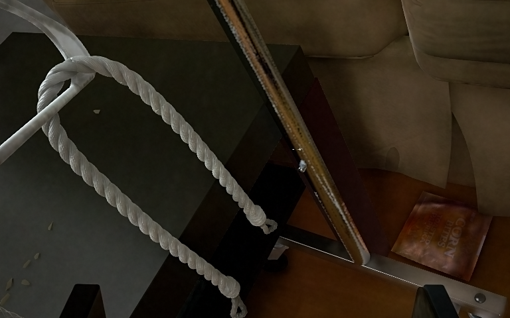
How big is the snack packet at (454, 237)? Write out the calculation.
True size ≈ 12.0 cm
Endpoints: (407, 219), (481, 247)
Apparent size = √((481 − 407)² + (247 − 219)²) = 79 px
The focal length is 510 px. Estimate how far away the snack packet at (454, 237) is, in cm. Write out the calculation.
Depth = focal length × true size ÷ apparent size = 510 × 12.0 ÷ 79 = 77.5 cm
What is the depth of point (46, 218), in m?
0.502
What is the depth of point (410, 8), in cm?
52.7
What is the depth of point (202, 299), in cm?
65.0
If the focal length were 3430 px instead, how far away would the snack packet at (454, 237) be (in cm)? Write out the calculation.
Depth = focal length × true size ÷ apparent size = 3430 × 12.0 ÷ 79 = 521.0 cm
